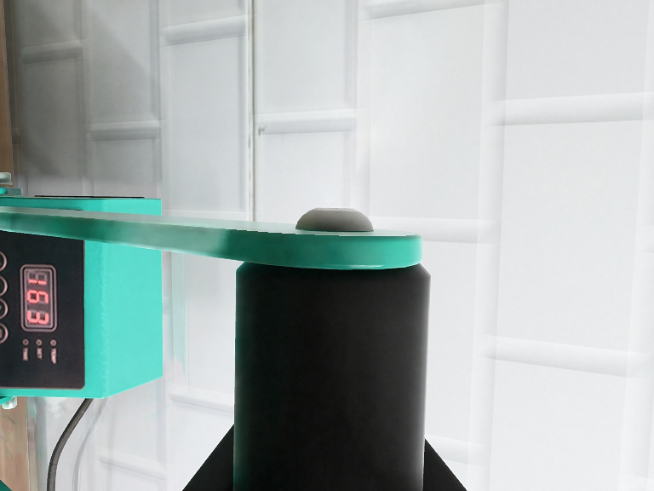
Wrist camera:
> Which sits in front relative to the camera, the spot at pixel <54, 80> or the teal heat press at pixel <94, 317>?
the teal heat press at pixel <94, 317>
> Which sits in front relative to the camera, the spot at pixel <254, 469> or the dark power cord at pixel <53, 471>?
the spot at pixel <254, 469>
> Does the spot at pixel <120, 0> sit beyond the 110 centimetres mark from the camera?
no
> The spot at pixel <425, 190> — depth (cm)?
37.2 centimetres
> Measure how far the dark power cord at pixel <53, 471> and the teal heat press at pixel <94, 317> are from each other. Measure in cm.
23.1 centimetres
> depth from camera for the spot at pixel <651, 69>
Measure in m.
0.311 metres
